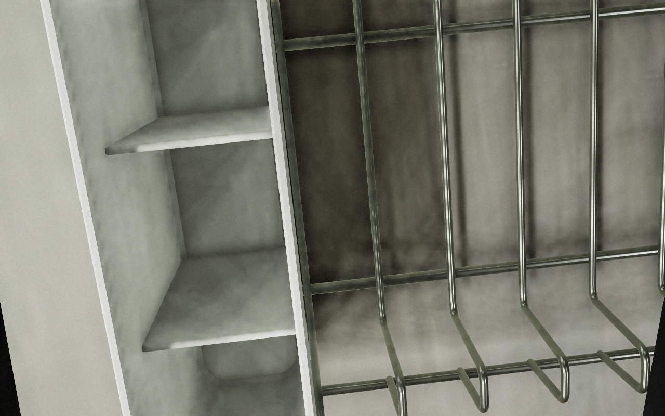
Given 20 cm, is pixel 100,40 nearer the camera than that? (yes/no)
yes
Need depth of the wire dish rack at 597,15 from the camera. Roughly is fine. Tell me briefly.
Looking through the camera, the wire dish rack at 597,15 is about 22 cm away.
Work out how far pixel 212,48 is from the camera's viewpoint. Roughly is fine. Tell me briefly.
In this image, the depth of pixel 212,48 is roughly 21 cm.
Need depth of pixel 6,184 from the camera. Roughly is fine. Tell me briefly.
Seen from the camera, pixel 6,184 lies at a depth of 24 cm.
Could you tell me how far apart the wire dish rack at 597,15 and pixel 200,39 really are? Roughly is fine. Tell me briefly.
Measured point to point, the wire dish rack at 597,15 and pixel 200,39 are 13 cm apart.
